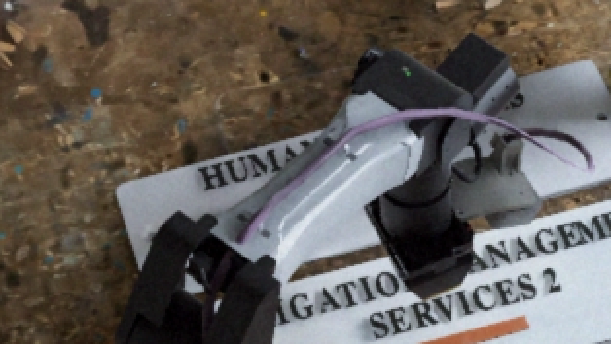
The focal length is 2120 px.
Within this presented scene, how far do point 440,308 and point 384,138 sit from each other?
33.8 centimetres

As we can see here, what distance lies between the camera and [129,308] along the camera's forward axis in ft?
4.777

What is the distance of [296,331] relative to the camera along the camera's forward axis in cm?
179.7

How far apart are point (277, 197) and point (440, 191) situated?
229mm

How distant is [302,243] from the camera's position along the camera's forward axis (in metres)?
1.457

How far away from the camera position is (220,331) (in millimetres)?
1419

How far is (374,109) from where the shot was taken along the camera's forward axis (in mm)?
1519

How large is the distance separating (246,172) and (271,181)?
45.6 centimetres

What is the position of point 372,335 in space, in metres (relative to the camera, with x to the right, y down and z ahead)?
(0.057, 0.138, 1.795)

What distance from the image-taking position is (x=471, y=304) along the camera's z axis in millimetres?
1810

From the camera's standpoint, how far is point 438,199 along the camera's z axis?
1644 millimetres

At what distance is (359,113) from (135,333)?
22.5 centimetres

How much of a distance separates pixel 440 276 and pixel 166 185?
0.326m

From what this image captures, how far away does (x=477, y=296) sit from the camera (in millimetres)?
1811

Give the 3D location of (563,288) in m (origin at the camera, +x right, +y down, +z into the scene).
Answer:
(0.220, 0.100, 1.817)

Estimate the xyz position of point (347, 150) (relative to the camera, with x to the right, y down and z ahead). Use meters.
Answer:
(0.029, -0.015, 1.488)

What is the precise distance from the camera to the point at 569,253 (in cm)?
183.6
